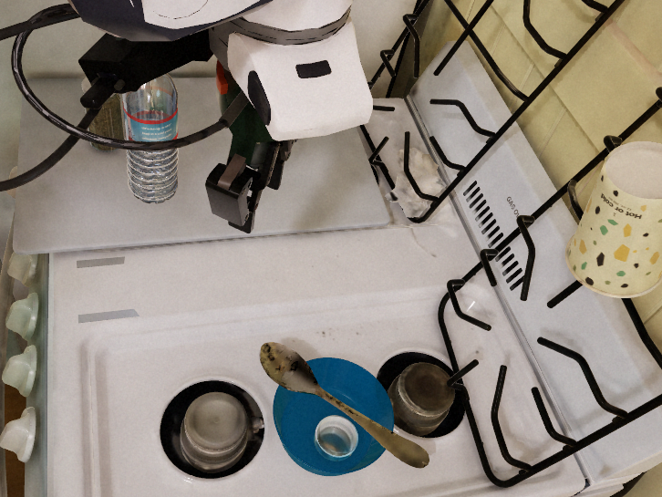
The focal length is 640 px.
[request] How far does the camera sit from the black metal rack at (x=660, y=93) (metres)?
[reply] 0.539 meters.
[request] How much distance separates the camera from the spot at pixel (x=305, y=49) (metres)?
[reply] 0.376 meters.
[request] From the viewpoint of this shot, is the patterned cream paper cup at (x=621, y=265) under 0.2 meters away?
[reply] No.
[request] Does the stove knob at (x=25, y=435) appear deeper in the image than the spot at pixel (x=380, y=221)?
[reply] No.
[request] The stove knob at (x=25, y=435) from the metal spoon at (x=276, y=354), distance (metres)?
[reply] 0.253 meters.
